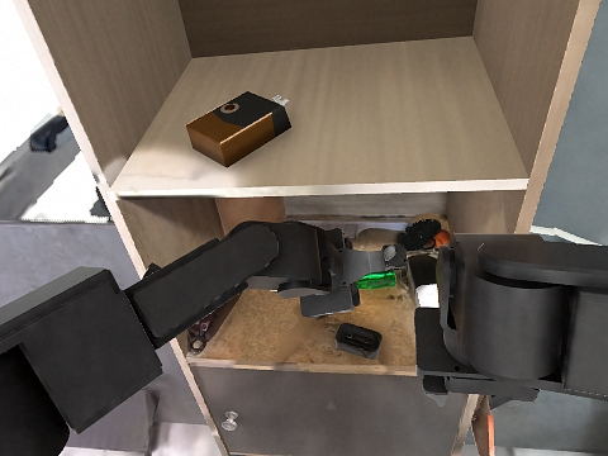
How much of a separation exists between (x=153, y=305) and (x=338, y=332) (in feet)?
1.010

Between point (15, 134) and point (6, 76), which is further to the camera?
point (15, 134)

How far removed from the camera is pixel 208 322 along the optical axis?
0.651 metres

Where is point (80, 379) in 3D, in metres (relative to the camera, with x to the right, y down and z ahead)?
(-0.164, 0.111, 0.353)

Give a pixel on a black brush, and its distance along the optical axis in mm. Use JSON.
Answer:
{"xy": [419, 237], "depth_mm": 752}

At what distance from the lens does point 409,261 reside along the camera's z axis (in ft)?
2.343

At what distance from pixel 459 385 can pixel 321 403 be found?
0.338m

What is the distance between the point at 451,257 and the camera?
0.344 meters

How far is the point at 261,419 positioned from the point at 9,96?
610 mm

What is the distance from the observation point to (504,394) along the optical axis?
39.3cm

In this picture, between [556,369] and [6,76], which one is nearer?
[556,369]

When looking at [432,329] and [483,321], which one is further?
[432,329]

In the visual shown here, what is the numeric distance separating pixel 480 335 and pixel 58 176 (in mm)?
728

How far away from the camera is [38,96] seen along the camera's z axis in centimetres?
68.7

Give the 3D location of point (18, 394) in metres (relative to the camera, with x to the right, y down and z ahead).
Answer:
(-0.199, 0.116, 0.332)

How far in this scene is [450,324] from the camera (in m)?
0.358

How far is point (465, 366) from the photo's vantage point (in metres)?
0.387

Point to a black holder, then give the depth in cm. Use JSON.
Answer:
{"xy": [370, 355], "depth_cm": 61.8}

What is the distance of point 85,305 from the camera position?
357 millimetres
